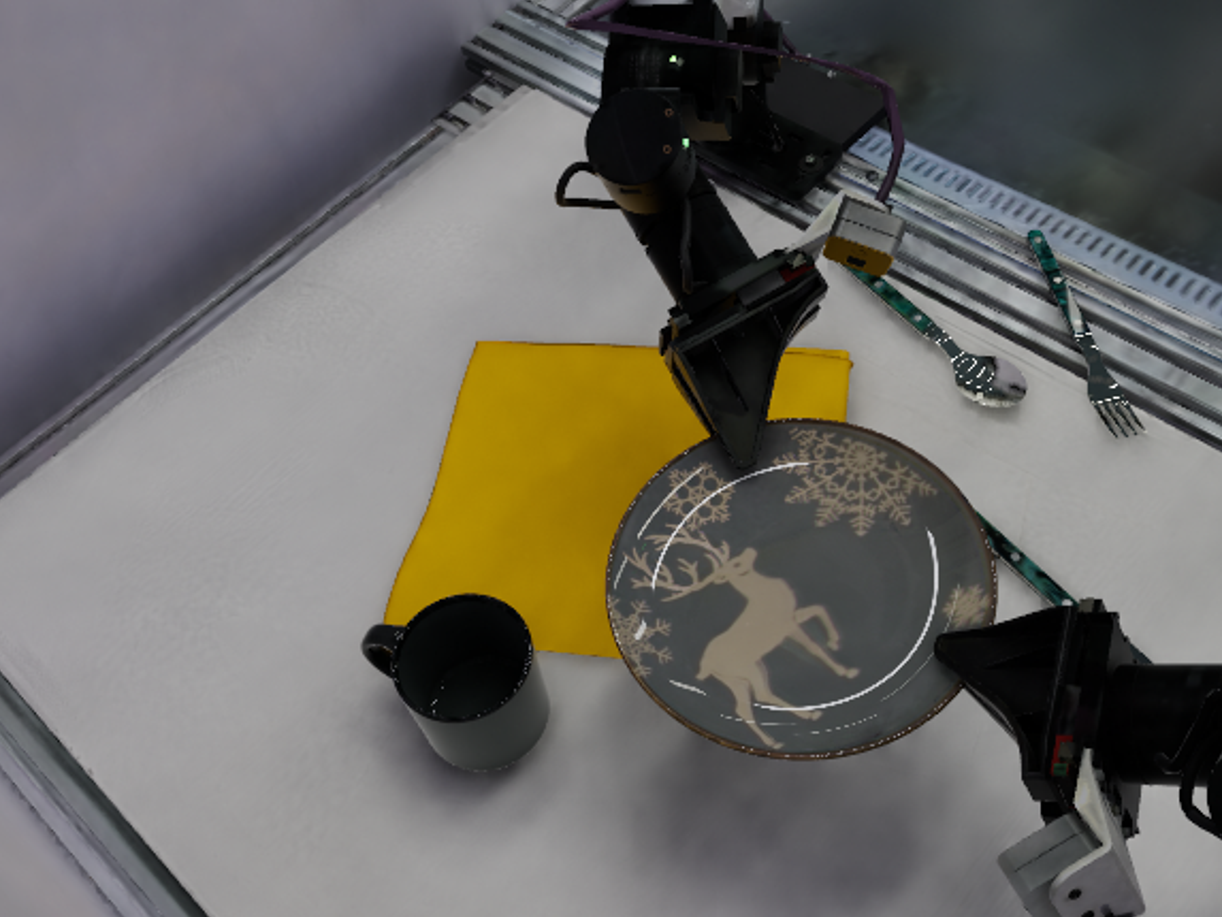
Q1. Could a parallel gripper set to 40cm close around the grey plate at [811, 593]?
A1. Yes.

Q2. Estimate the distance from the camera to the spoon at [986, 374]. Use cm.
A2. 100.5

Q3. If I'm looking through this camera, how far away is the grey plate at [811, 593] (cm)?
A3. 76.1

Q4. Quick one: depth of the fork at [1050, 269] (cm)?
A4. 104.2

